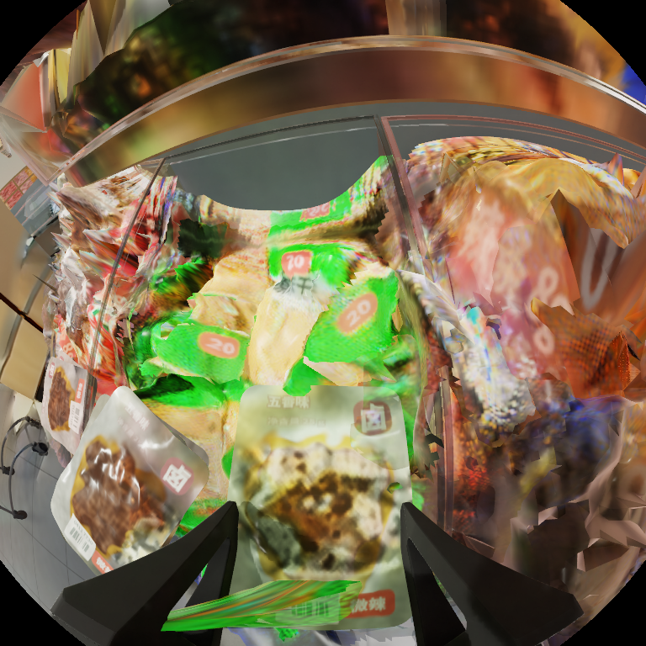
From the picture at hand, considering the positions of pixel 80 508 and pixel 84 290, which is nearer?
pixel 80 508

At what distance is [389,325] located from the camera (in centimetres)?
11.1

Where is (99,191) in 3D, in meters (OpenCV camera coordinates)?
(-0.191, -0.113, 0.162)

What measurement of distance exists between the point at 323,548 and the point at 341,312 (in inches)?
4.19

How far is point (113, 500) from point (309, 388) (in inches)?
4.83

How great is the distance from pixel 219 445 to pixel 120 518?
0.267 ft

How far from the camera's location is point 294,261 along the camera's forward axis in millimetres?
147

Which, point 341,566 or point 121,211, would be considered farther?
point 121,211

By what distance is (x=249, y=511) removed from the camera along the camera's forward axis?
0.292ft

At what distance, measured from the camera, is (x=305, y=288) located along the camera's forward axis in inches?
5.79

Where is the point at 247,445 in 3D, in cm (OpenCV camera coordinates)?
(-3.3, 5.4, 11.0)

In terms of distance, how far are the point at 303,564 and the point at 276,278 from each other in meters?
0.156

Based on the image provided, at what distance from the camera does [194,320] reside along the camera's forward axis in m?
0.165

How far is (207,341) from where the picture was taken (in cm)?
15.4

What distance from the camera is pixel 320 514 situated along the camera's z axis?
8.9 cm

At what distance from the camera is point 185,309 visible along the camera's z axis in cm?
19.3

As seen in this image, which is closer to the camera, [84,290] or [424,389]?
[424,389]
